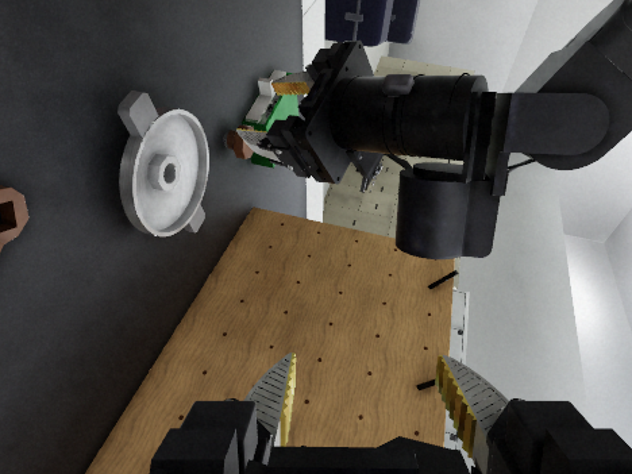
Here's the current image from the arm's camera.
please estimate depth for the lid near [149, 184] 35.8 cm
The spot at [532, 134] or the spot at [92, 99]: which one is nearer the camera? The spot at [532, 134]
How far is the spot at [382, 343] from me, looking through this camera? 47.3 cm
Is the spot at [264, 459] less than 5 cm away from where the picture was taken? No
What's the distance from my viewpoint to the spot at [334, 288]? 53.0 cm
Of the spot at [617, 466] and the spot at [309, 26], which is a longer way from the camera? The spot at [309, 26]
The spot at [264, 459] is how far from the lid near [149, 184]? 30.4 cm
